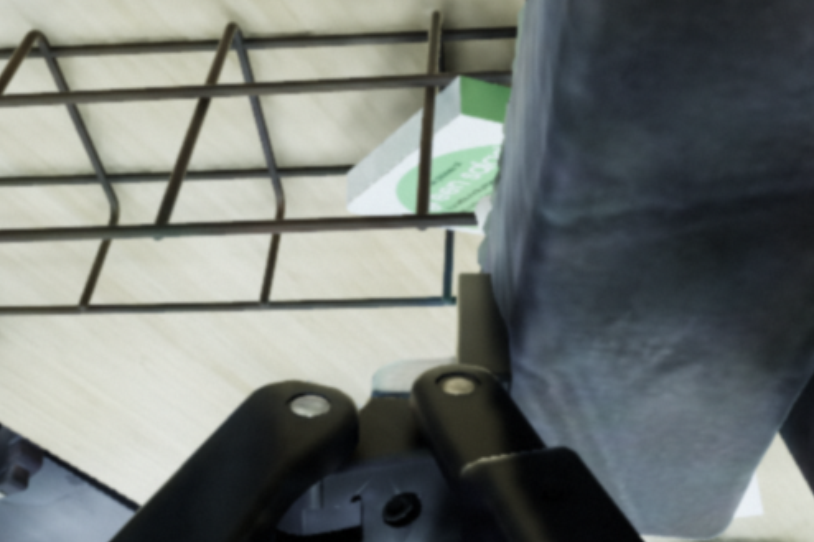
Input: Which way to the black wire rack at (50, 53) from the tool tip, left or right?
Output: Left for the black wire rack at (50, 53).
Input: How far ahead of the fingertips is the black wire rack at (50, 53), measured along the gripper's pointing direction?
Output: 18.1 centimeters more.
